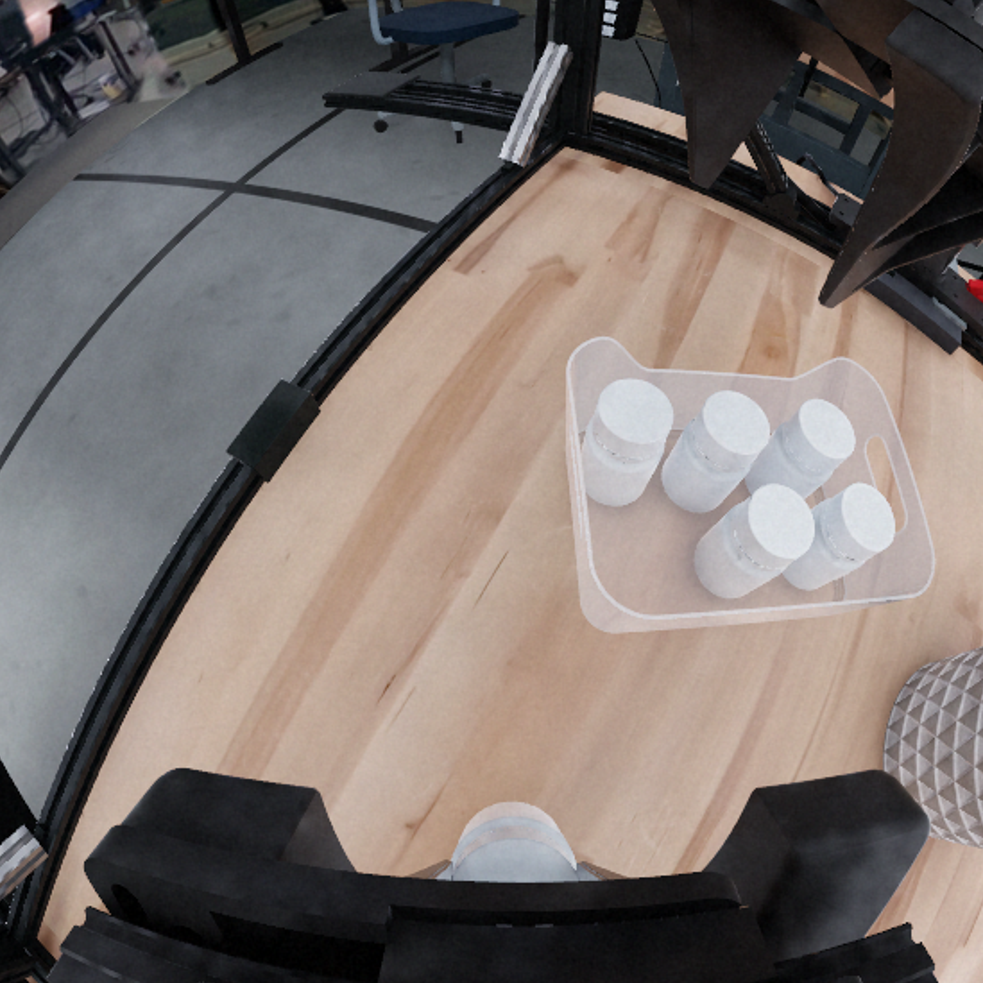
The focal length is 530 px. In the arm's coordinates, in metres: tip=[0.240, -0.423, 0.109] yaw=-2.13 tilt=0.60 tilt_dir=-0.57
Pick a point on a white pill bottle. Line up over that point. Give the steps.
White pill bottle: at (736, 579)
Going straight down, the gripper lands at: (508, 834)
Gap right in the image ≈ 0.117 m
Gap up in the image ≈ 0.117 m
Image right, in the arm's axes = (cos(yaw), sin(yaw)) = (cos(-2.13), sin(-2.13)) = (-0.531, -0.848)
Image up, in the arm's axes = (-sin(yaw), cos(yaw)) = (0.848, -0.531)
Move = gap right * image right + gap up * image up = 0.117 * (-0.531, -0.848) + 0.117 * (0.848, -0.531) = (0.037, -0.161) m
Goal = tip + move = (0.240, -0.423) + (0.037, -0.161) = (0.277, -0.584) m
Length of the move = sqrt(0.037^2 + (-0.161)^2) = 0.165 m
Lined up already (within 0.02 m)? 0.165 >= 0.02, so no
